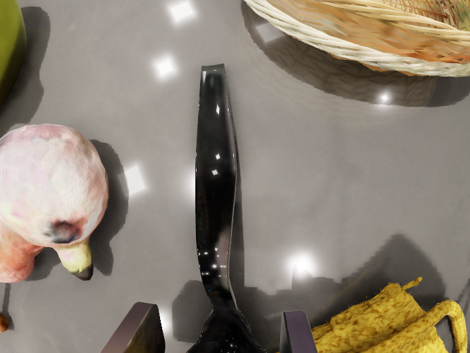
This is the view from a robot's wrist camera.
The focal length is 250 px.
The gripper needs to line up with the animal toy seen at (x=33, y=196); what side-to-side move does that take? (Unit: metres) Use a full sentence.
The side offset from the fingertips to the animal toy seen at (x=33, y=196) works out to 0.09 m left.

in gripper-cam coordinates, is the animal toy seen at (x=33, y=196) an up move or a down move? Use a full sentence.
In the gripper's camera frame, the direction toward the animal toy seen at (x=33, y=196) is up.

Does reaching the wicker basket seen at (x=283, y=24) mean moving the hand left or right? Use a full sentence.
To line up with the wicker basket seen at (x=283, y=24), the gripper must shift right.

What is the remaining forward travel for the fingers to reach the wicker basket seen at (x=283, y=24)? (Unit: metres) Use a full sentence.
Moving straight along its axis, the tool tip reaches the level of the wicker basket seen at (x=283, y=24) after 0.06 m.

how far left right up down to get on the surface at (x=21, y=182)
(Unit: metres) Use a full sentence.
Centering the claw on the surface at (x=21, y=182) means moving it 0.10 m left and 0.04 m up.

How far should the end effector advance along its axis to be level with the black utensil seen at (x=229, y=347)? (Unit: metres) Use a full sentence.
Projected onto the approach axis, the distance from the fingertips to the black utensil seen at (x=229, y=347) comes to 0.06 m.

